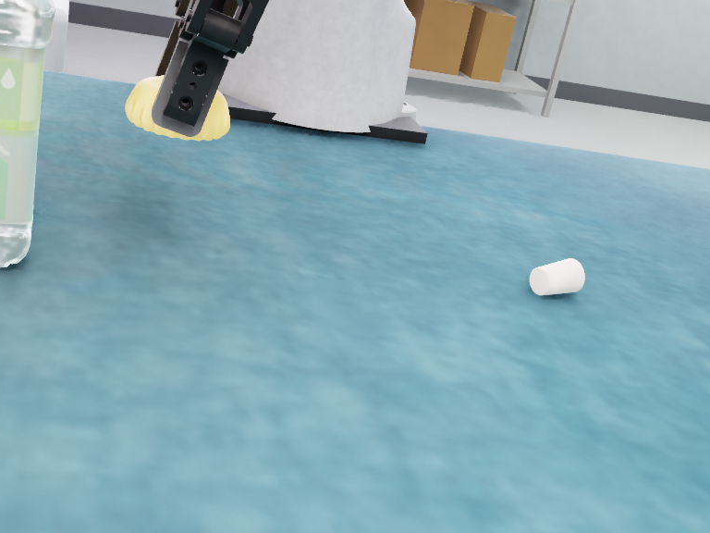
Question: Which is the far one, the spot at column 132, row 512 or the spot at column 231, row 394?
Answer: spot at column 231, row 394

Question: Which is the far one, the spot at column 469, row 348 or the spot at column 670, row 519?
Answer: spot at column 469, row 348

Question: Which is the far one, the spot at column 264, row 118 or the spot at column 611, row 488?
Answer: spot at column 264, row 118

Question: How far into the scene is the spot at column 387, row 396, counting from the camera? (in m) Digits only.
Answer: 0.422

Question: Estimate the true distance between the spot at column 387, row 396 and the spot at column 670, row 519. (in m) Digits only.
Answer: 0.119

